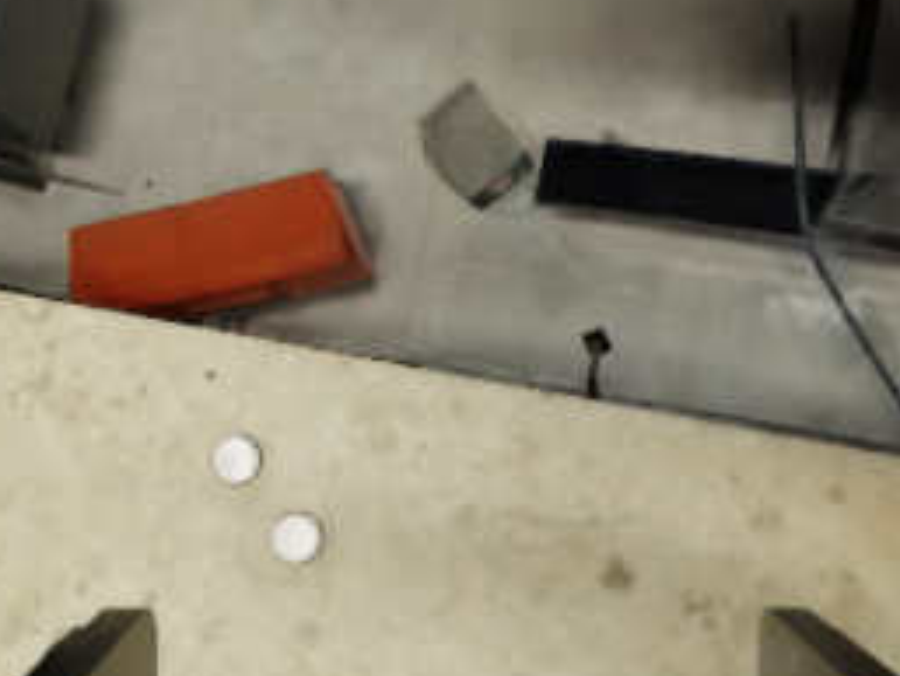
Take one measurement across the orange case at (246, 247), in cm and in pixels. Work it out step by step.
Real span ≈ 31.1 cm
Edge pixels: (70, 289), (353, 223)
Span in the image = √((353 − 70)² + (289 − 223)²) = 291 px
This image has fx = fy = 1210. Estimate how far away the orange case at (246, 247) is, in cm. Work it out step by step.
Depth = focal length × real span / span in the image = 1210 × 31.1 / 291 = 129.3 cm
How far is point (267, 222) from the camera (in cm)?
126.5
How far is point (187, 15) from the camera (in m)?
1.404
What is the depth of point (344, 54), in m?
1.365
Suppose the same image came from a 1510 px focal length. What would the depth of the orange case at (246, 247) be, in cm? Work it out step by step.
Depth = focal length × real span / span in the image = 1510 × 31.1 / 291 = 161.4 cm
